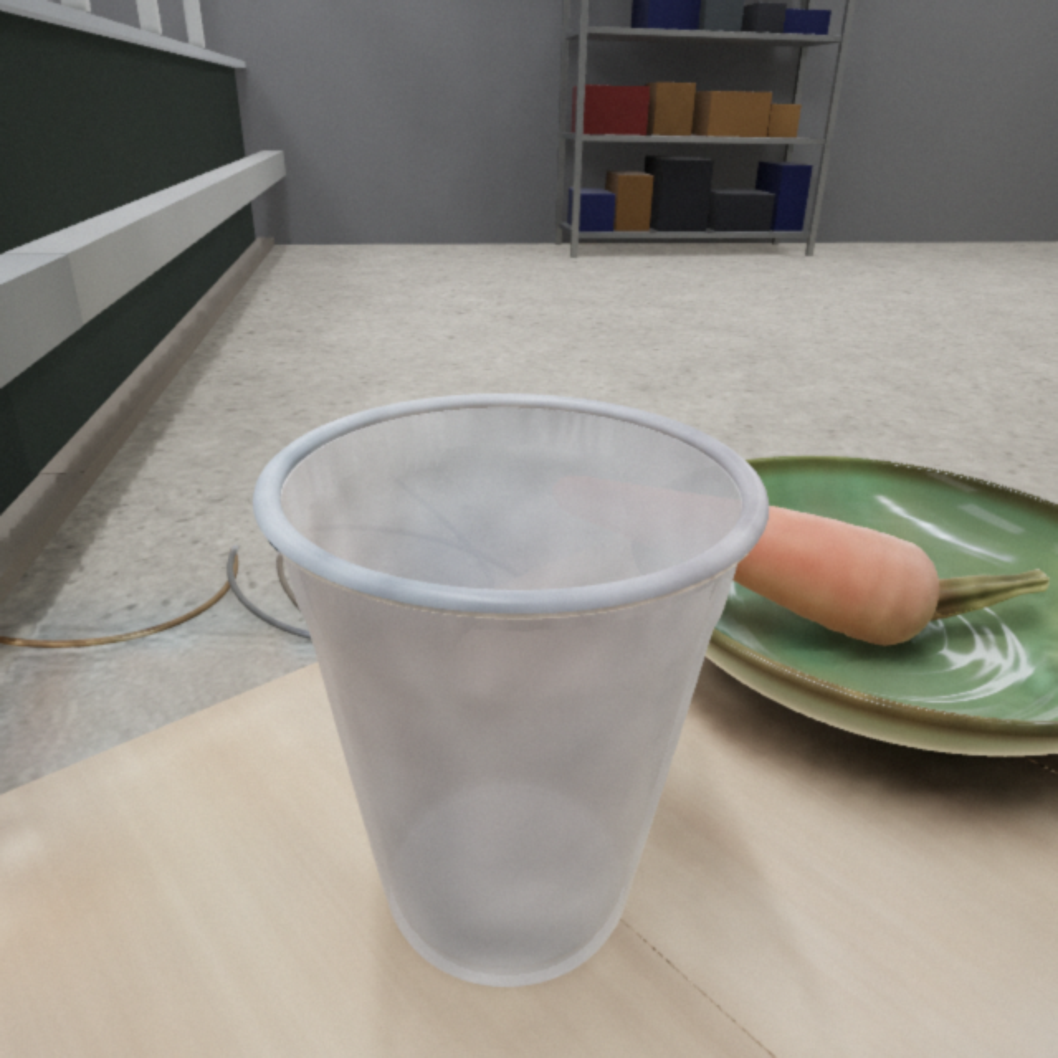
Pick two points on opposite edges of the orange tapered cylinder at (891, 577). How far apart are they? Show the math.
Real span ≈ 4.0 cm
Endpoints: (875, 644), (901, 539)
Span in pixels = sqrt((901 - 875)^2 + (644 - 539)^2) = 108 px
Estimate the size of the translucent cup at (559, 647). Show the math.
Real span ≈ 12.2 cm
Endpoints: (472, 394), (636, 870)
Span in pixels = sqrt((636 - 472)^2 + (870 - 394)^2) = 503 px
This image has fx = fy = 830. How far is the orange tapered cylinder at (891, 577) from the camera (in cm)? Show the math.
Depth = focal length * real span / span in pixels = 830 * 4.0 / 108 = 30.7 cm
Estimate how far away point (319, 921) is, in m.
0.21
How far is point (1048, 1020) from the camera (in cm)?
19.5
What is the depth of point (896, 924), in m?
0.22
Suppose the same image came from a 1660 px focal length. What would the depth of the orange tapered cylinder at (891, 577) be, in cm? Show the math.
Depth = focal length * real span / span in pixels = 1660 * 4.0 / 108 = 61.5 cm
